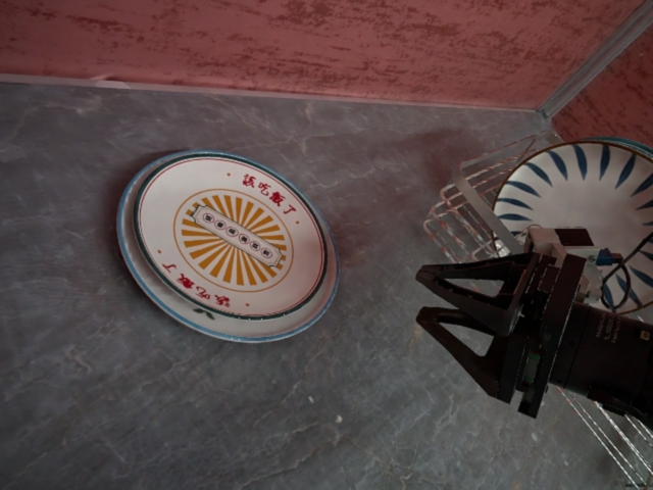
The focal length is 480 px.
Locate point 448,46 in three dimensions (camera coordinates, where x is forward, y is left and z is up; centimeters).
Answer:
(75.3, -19.0, 31.0)

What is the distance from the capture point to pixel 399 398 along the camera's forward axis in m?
0.447

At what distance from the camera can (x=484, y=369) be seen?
33.6cm

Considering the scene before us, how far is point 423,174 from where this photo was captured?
2.277 ft

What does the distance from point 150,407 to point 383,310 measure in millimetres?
248

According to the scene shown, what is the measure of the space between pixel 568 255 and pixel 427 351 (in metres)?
0.220

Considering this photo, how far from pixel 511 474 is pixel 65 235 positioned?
0.451 meters

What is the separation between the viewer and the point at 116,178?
17.13 inches

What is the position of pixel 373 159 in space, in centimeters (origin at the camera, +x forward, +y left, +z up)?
(65.3, -6.4, 11.5)

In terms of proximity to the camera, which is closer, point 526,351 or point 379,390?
point 526,351

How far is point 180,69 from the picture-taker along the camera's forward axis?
1.843 ft

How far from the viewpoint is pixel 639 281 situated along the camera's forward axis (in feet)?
1.710

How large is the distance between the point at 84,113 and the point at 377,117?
408mm

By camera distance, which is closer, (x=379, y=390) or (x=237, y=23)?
(x=379, y=390)

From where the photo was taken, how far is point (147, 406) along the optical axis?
0.338 metres

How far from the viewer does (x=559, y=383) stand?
0.305 metres

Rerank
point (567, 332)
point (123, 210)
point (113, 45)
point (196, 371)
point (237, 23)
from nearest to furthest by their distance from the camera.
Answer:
point (567, 332)
point (196, 371)
point (123, 210)
point (113, 45)
point (237, 23)
